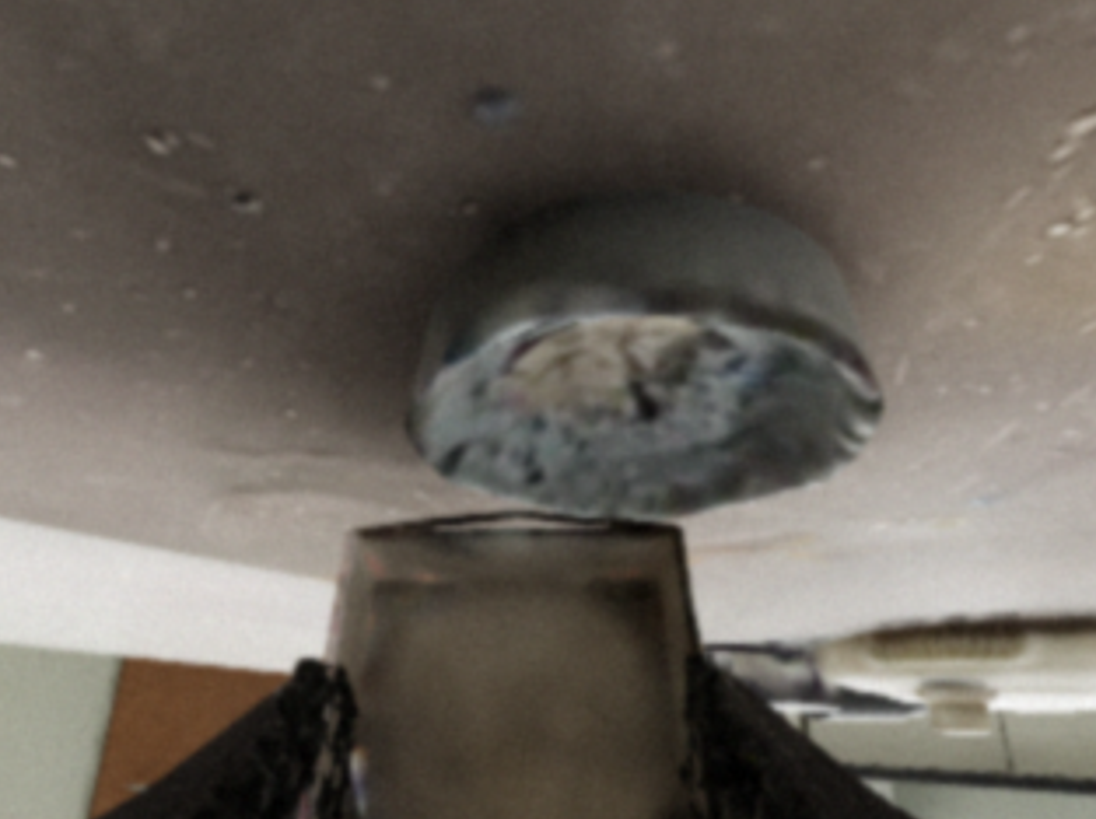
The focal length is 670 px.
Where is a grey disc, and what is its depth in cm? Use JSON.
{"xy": [593, 376], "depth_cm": 8.4}
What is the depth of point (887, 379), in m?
0.084
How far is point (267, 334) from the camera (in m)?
0.081
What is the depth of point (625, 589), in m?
0.115
